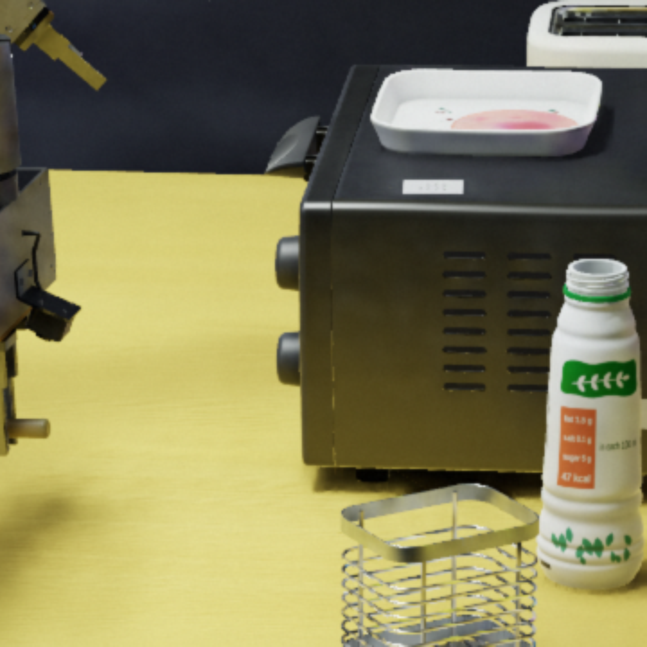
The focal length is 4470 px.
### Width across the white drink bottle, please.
0.2 ft

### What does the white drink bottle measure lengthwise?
0.7 ft

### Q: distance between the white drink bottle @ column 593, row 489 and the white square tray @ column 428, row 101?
1.4 ft

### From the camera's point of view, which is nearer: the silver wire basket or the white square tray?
the silver wire basket

